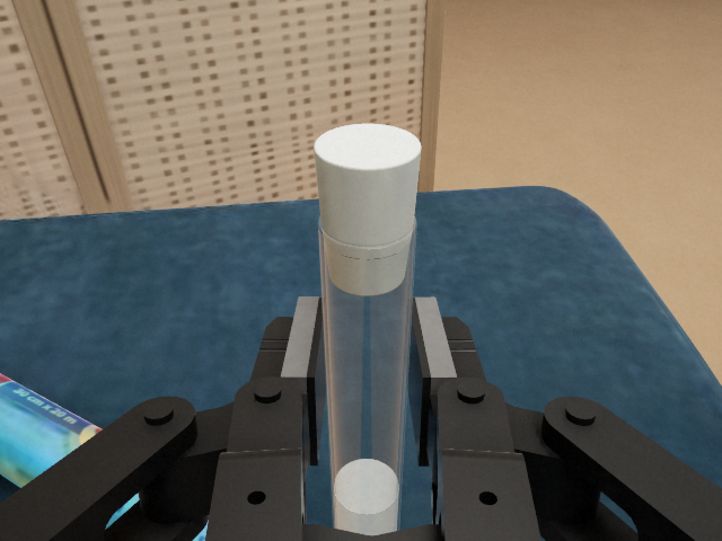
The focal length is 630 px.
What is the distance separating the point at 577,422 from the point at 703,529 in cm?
2.5

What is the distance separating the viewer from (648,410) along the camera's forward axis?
0.393 meters

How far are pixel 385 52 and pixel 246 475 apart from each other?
90.9 cm

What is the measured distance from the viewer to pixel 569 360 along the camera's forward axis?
1.401ft

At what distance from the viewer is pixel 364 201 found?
0.378ft

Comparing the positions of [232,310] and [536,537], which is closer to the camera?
[536,537]

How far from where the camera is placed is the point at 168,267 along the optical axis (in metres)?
0.512

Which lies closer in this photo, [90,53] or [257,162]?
[90,53]

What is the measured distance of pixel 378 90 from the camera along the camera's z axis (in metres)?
0.960

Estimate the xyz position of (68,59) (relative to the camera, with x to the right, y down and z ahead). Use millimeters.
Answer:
(-353, -255, 765)

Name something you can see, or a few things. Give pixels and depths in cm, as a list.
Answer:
- clear test tube [355, 335]: 13.4 cm

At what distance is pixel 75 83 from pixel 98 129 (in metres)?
0.064

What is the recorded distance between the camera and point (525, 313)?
0.463m

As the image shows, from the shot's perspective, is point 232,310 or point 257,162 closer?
point 232,310

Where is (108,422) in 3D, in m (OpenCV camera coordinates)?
(-0.156, 0.094, 0.394)

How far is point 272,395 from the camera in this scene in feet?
0.370

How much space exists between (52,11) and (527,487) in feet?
2.672

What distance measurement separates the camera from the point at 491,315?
0.462m
